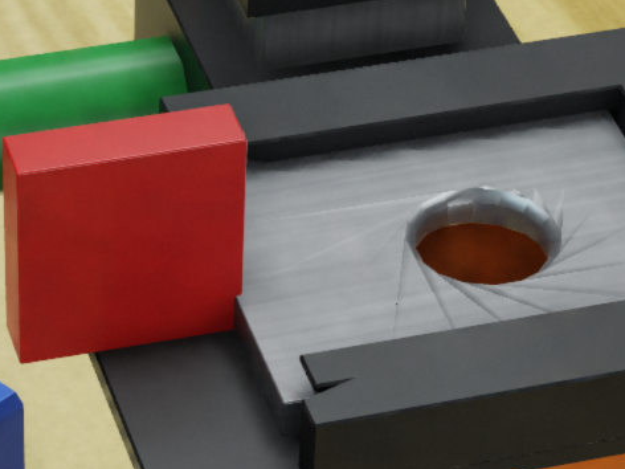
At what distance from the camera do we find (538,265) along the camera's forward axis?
0.399 m

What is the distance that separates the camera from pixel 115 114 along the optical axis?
1.364ft

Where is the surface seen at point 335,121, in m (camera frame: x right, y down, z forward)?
(0.003, -0.013, 0.386)

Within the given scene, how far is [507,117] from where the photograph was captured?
1.285ft

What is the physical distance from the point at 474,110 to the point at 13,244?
63 millimetres

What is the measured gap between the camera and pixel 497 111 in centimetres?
39.1

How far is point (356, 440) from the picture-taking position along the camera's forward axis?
1.139 ft

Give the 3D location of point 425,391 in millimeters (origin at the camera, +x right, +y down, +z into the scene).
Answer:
(12, 16, 349)

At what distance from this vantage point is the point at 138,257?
0.359 metres

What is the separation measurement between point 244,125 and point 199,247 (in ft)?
0.092

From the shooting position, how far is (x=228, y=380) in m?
0.363

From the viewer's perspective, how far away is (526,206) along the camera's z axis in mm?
383

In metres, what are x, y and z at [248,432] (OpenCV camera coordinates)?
(-0.007, 0.021, 0.357)

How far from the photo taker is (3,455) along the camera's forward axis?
1.874 ft

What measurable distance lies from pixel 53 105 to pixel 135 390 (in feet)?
0.207
